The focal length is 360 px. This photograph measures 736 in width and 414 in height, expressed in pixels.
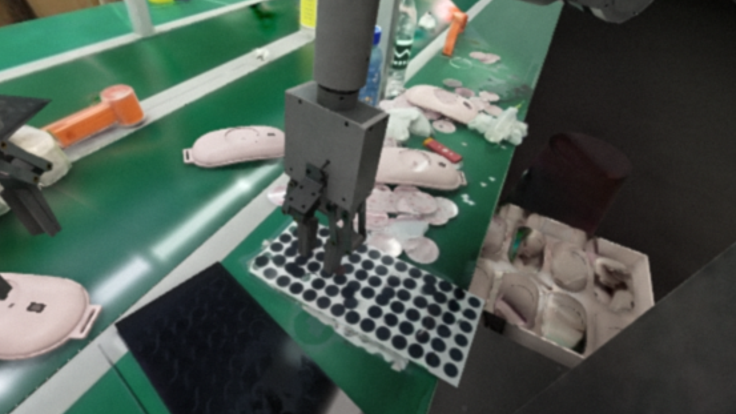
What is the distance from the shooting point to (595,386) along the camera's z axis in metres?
0.37

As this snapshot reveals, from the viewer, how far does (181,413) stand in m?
0.32

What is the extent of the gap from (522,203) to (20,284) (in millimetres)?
1558

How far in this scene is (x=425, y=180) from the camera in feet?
1.97

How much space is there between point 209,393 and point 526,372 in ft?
2.12

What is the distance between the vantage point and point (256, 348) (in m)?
0.38

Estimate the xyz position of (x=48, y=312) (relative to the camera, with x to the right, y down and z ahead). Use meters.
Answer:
(-0.337, 0.110, 0.354)

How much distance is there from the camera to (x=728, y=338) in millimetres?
247

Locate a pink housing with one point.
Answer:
(49,320)

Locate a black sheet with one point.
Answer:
[183, 337]

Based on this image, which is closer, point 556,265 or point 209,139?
point 209,139

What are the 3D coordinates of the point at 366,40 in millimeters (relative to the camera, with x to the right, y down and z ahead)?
(-3, -126, 274)

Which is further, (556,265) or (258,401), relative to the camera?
(556,265)

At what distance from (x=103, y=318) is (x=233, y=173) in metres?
0.28

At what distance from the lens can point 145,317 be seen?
383 mm

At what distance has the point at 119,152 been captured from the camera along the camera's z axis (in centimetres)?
59.2

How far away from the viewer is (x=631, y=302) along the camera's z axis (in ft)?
3.01

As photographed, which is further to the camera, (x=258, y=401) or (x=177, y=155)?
(x=177, y=155)

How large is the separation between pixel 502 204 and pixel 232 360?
36.40 inches
